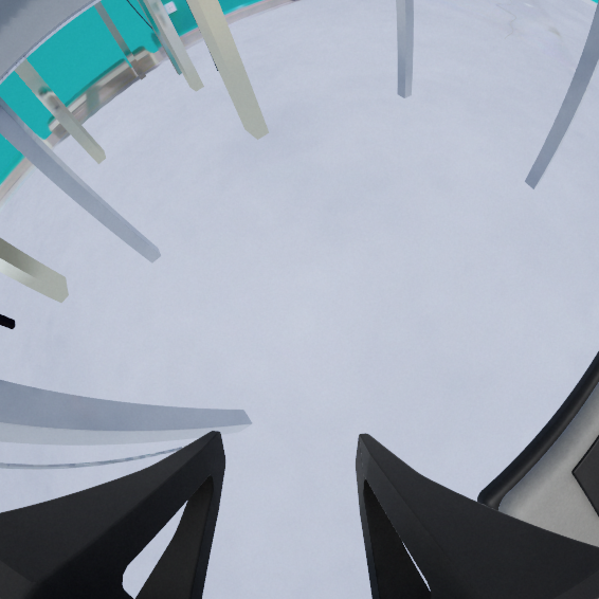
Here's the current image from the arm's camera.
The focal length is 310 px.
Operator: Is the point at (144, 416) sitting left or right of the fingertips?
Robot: Left.
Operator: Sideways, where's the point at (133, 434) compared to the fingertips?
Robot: 19.3 cm left.
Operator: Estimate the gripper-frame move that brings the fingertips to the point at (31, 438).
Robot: 23.1 cm left, 9.3 cm down, 5.9 cm forward.
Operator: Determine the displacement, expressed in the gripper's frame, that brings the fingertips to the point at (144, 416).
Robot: 19.3 cm left, 15.4 cm down, 20.2 cm forward.
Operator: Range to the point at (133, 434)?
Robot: 28.7 cm.
